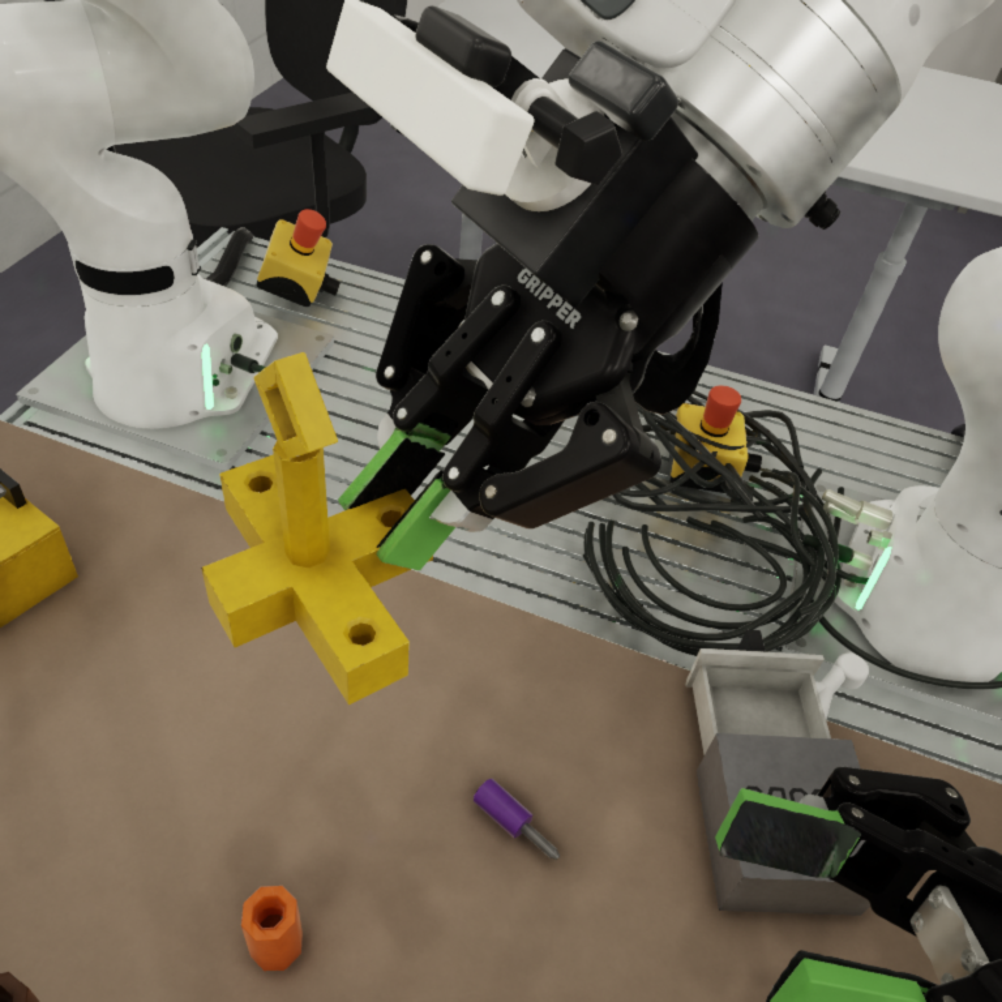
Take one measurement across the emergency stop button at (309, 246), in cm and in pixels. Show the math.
Physical size ≈ 11.3 cm
Edges: (291, 301), (320, 214)
Apparent size = √((320 - 291)² + (301 - 214)²) = 92 px
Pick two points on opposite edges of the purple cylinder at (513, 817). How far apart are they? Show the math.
Physical size ≈ 6.0 cm
Edges: (479, 786), (558, 858)
Apparent size = √((558 - 479)² + (858 - 786)²) = 107 px
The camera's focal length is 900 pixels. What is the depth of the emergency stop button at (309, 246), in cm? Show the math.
Distance = focal length · physical size / apparent size = 900 · 11.3 / 92 = 110.5 cm
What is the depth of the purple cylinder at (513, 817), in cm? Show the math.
Distance = focal length · physical size / apparent size = 900 · 6.0 / 107 = 50.5 cm
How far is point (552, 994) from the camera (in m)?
0.477
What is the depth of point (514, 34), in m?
1.855
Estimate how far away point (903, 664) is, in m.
0.815
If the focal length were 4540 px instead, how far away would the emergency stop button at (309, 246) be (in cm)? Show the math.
Distance = focal length · physical size / apparent size = 4540 · 11.3 / 92 = 557.6 cm
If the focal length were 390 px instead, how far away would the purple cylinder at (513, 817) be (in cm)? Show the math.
Distance = focal length · physical size / apparent size = 390 · 6.0 / 107 = 21.9 cm
